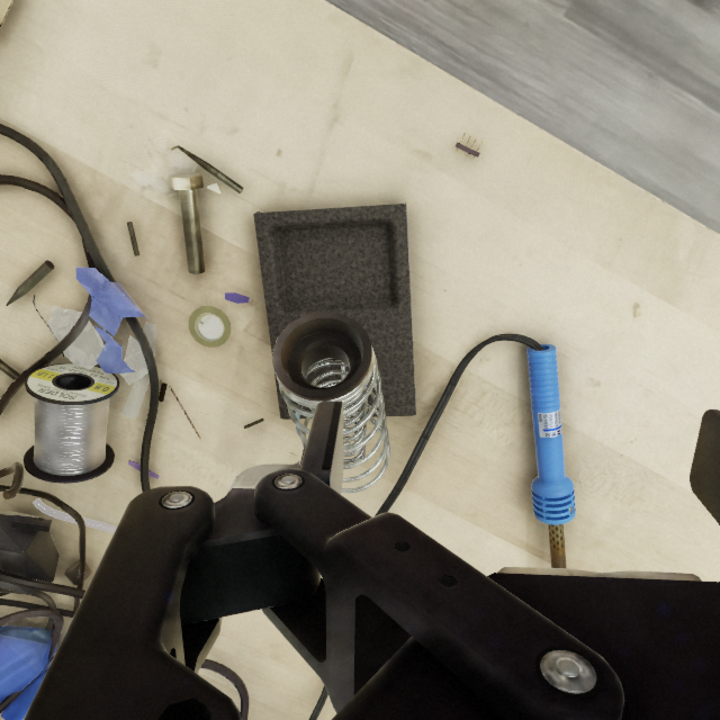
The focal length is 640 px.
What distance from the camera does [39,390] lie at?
1.213ft

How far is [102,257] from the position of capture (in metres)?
0.39

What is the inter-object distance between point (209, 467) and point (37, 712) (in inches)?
14.66

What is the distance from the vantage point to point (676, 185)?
3.979 ft

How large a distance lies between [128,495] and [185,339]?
0.421ft

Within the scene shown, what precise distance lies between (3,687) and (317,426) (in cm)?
48.2

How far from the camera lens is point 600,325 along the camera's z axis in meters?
0.37

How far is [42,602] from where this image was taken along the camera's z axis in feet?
1.61

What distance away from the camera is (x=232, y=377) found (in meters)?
0.41

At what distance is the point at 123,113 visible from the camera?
0.35m

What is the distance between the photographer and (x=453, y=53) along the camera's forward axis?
116.5 centimetres

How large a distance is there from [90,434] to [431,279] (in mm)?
223

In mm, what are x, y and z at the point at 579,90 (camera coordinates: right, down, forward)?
(400, -490, 1169)

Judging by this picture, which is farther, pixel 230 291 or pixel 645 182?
pixel 645 182

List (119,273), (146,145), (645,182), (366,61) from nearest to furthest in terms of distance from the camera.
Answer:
(366,61)
(146,145)
(119,273)
(645,182)

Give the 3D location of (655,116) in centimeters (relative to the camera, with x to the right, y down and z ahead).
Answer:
(53.9, -44.4, 117.3)

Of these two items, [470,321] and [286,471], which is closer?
[286,471]

